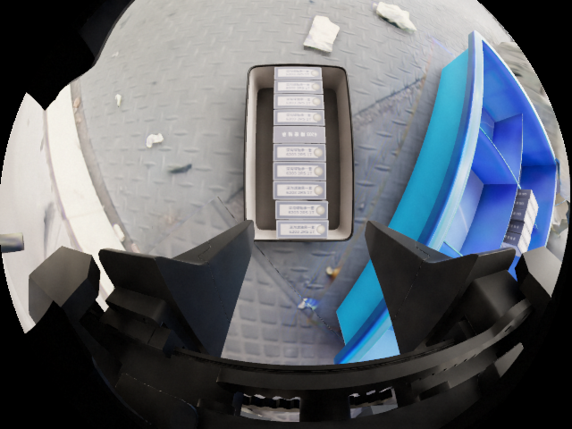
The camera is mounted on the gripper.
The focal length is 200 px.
How much distance separates the camera from the white paper scrap at x=325, y=29? A rough figure will do.
=> Roughly 18 centimeters
How much distance separates the camera from the crumpled white paper at x=386, y=14? A rough figure will do.
=> Roughly 17 centimeters
How much distance separates the camera from the small box at x=293, y=207? A rough figure will do.
=> Roughly 17 centimeters
How much distance separates the camera from the spot at x=264, y=6? A rough figure will do.
=> Roughly 18 centimeters
